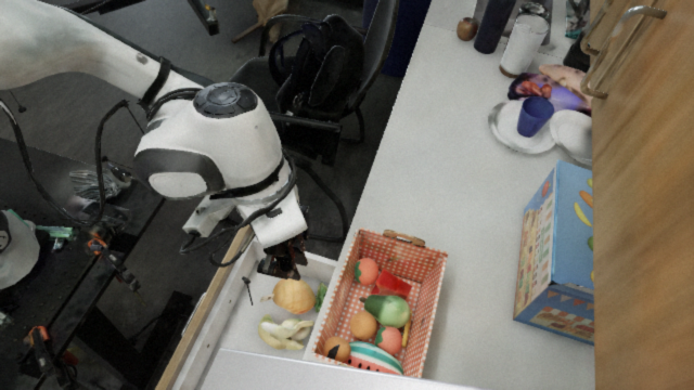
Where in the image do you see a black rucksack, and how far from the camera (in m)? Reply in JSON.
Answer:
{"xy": [322, 95], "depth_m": 1.501}

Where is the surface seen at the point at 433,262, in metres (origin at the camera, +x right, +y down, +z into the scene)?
(0.166, 0.131, 0.907)

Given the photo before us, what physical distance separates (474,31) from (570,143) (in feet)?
1.492

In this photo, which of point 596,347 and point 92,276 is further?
point 92,276

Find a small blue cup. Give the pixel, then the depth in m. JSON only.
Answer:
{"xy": [532, 119], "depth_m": 1.153}

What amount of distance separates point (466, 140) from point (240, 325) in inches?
27.89

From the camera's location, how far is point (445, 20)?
149.7 centimetres

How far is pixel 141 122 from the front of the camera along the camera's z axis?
90.46 inches

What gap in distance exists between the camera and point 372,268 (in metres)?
0.905

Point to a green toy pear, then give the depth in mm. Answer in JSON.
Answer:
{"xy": [389, 316], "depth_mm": 841}

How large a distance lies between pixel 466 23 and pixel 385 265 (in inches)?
33.27

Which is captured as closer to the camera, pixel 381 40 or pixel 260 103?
pixel 260 103

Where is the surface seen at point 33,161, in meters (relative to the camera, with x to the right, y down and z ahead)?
(-0.792, -0.083, 1.185)

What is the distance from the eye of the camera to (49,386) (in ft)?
5.200

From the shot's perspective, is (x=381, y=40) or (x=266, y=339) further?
(x=381, y=40)

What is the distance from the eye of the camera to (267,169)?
572 millimetres

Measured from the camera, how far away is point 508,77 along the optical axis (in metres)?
1.356

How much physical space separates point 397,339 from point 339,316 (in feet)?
0.391

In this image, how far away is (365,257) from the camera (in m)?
0.943

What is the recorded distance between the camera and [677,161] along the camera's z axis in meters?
0.346
